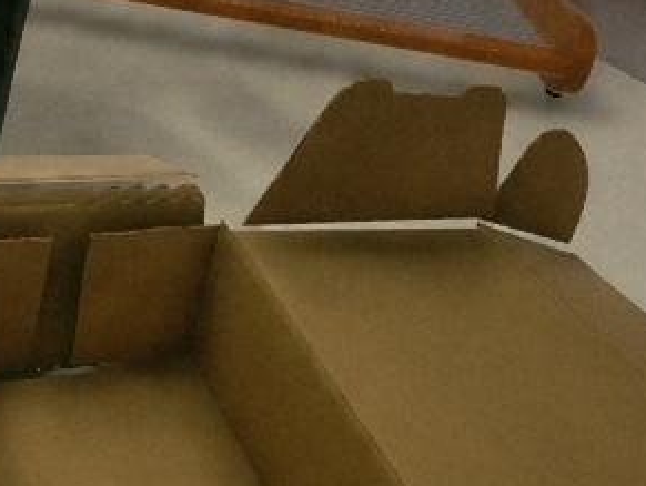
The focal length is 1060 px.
camera-to-point at (327,12) distance ... 54.1 centimeters
estimated depth of the point at (449,302) ... 30.0 centimeters
camera range to the point at (81,407) ... 29.6 centimeters
farther from lens, the point at (347,482) or the point at (360,269) ... the point at (360,269)
Euclidean the point at (360,269)–the point at (81,407) ... 8.7 centimeters
est. distance the point at (347,482) to the point at (449,302) ... 7.1 centimeters
the point at (280,163) camera distance ... 45.3 centimeters
distance camera to the point at (587,309) ... 32.5 centimeters
